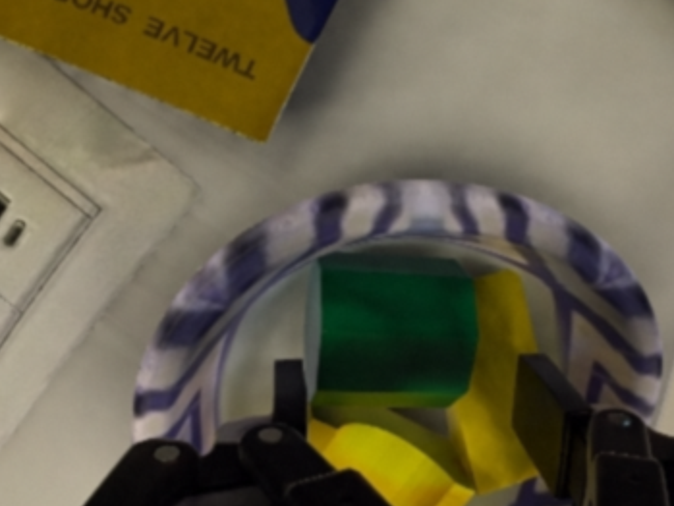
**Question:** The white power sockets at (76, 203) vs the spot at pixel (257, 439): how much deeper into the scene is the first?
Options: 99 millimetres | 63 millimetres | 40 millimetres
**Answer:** 63 millimetres

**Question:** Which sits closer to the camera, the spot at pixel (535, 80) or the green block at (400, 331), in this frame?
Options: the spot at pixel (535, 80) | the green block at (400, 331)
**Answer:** the green block at (400, 331)

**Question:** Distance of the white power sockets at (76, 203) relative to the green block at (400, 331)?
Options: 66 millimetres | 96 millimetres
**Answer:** 96 millimetres

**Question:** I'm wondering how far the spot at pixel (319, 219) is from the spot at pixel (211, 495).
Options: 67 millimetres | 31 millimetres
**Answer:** 67 millimetres

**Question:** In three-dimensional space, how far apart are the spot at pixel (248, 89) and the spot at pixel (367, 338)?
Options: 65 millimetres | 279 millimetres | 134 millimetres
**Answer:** 65 millimetres

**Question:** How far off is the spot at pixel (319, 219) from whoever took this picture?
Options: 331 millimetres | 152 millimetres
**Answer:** 152 millimetres

